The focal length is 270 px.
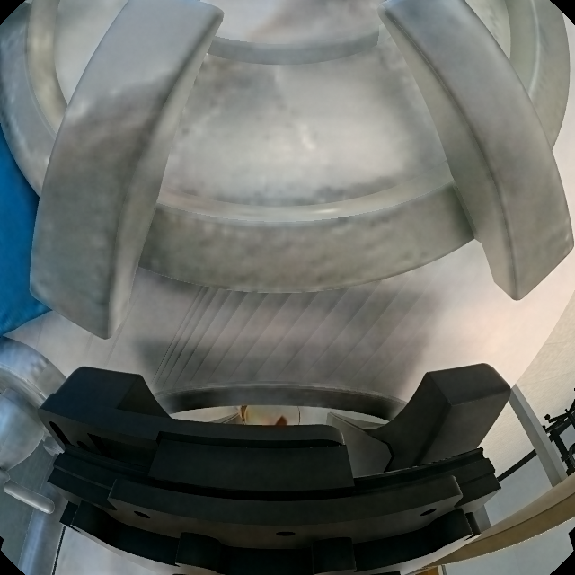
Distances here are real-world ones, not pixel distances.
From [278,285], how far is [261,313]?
0.057 ft

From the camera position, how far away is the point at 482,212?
32mm

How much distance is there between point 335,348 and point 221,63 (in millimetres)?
69

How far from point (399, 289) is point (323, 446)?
1.58 inches

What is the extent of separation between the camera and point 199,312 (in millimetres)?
62

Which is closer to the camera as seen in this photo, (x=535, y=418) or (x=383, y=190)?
(x=383, y=190)

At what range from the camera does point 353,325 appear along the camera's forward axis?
66 mm

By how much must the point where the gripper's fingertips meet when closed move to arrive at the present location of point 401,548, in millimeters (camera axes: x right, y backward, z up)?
(20, 121, 36)

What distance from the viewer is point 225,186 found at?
0.152 feet

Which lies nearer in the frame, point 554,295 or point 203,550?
point 203,550

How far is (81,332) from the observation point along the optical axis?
2.61 inches

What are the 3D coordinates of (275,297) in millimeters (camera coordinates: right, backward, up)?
(-3, -61, -2)

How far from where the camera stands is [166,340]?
0.220ft

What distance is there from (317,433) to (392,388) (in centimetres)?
5.5

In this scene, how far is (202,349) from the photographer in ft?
0.226

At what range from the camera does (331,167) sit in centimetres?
4.5

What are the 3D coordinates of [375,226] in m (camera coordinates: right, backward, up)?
(0.015, -0.042, 0.010)

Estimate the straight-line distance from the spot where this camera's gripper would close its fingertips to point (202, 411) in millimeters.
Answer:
55

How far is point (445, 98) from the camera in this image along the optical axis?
0.071 ft

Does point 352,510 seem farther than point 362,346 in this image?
No

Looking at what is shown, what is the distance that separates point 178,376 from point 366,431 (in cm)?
6.6

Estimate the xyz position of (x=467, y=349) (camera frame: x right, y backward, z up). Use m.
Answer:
(0.060, -0.073, -0.021)

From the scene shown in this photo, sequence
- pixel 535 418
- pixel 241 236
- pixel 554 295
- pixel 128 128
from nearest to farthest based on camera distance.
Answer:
pixel 128 128, pixel 241 236, pixel 554 295, pixel 535 418

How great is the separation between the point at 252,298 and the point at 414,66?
54mm

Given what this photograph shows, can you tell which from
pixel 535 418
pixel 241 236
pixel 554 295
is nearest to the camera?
pixel 241 236

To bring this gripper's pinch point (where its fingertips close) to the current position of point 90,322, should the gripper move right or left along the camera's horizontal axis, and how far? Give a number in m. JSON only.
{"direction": "left", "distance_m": 0.028}

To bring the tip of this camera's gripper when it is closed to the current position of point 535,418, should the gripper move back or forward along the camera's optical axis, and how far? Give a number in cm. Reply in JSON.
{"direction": "forward", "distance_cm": 21.6}
